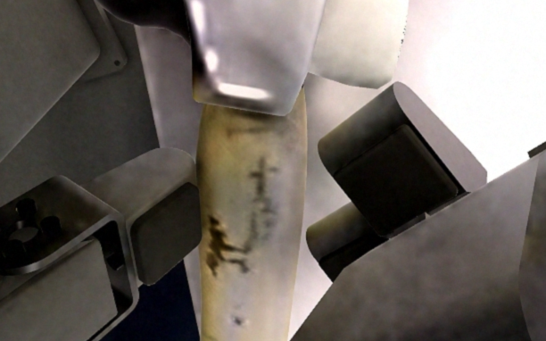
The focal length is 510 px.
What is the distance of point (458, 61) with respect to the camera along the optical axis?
0.480 feet

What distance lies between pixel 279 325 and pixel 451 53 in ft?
0.32

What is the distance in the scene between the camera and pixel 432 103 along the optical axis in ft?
0.51

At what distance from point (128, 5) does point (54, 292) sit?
62 millimetres

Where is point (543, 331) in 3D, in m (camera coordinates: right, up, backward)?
(0.013, -0.008, -0.024)

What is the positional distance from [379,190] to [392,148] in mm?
10

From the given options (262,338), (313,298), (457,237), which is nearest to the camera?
(457,237)

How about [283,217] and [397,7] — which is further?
[283,217]

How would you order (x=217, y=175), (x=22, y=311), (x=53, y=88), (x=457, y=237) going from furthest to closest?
(x=53, y=88)
(x=217, y=175)
(x=22, y=311)
(x=457, y=237)

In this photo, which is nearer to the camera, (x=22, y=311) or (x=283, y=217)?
(x=22, y=311)

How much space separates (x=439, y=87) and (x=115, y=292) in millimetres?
108

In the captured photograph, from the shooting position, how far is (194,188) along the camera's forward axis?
126 millimetres

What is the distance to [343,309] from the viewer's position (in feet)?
0.14

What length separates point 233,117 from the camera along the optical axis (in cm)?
12.0

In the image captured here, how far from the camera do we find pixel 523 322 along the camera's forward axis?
0.077 ft

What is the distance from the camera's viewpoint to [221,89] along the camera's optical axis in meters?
0.11

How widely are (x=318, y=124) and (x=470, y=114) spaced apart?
47 millimetres

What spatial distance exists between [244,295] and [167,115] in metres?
0.06

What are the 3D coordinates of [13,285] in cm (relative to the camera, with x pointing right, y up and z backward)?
(-5.0, -2.2, -9.8)

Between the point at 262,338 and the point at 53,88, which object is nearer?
the point at 262,338

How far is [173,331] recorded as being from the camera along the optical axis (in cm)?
143.4

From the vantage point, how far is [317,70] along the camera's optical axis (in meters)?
0.11

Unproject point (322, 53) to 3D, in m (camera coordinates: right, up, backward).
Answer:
(0.010, 0.024, -0.104)
